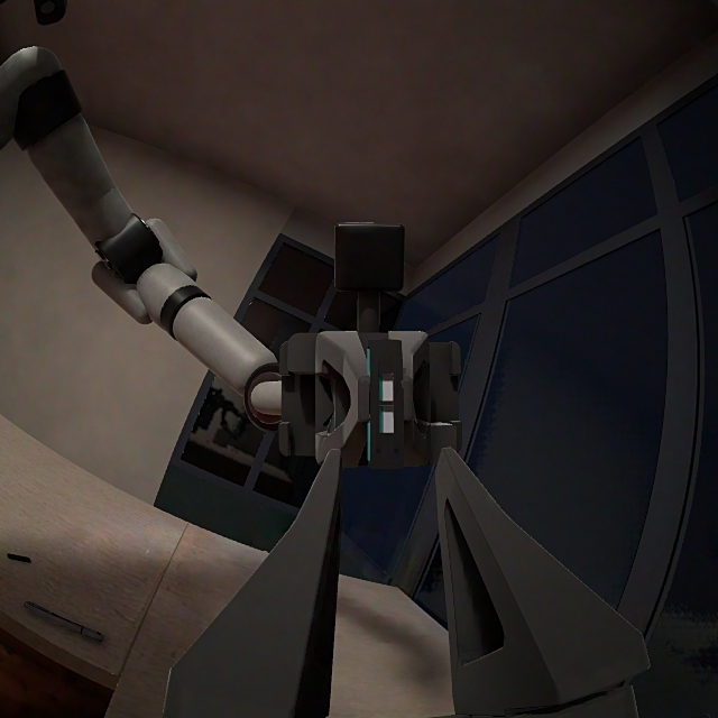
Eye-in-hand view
From the camera, how far is point (398,628) in cm?
=> 74.9
What's the depth to point (482,600) in cm?
=> 8.2
What's the depth to point (682,237) in cm?
=> 62.5
What's the camera's distance to point (349,599) in cm?
=> 86.8
dist point (399,114) to point (565,273) in cm?
=> 115.6
How far off is point (399,114) from whoever took this picture in cm?
=> 155.5
Work out how far point (113,497) is from the camera's viewpoint. I need it in cm.
=> 82.7
